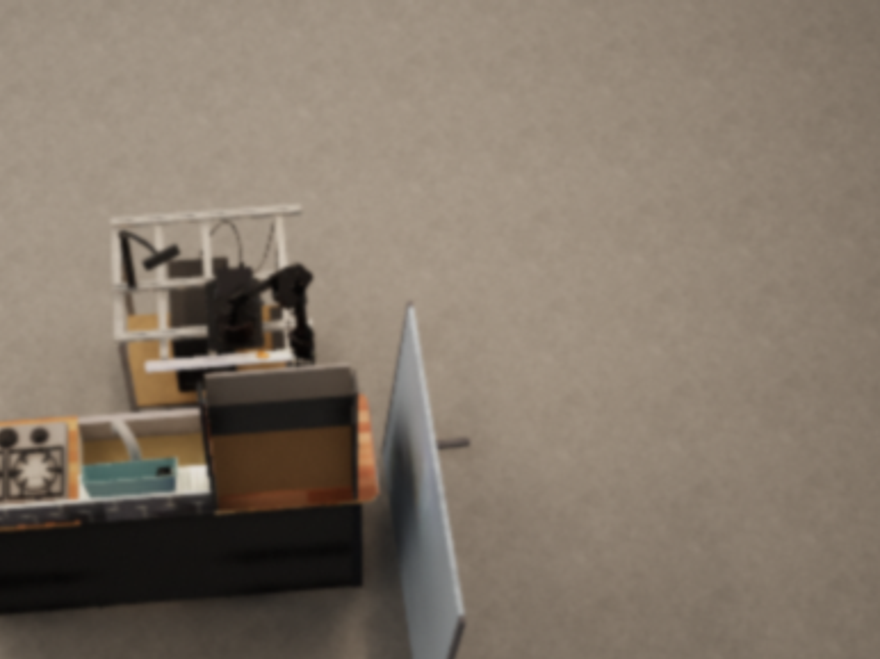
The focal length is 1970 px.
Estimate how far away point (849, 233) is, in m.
5.683
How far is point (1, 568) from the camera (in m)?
4.852
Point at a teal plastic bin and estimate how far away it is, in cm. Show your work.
Pixel: (115, 486)
Opposite edges: (80, 482), (177, 474)
Size in the image = sqrt((177 - 80)^2 + (482 - 474)^2) = 97 px
Actual size ≈ 23.2 cm
Depth = focal length * actual size / size in the image = 1970 * 23.2 / 97 = 471.2 cm
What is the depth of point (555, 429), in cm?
536.3
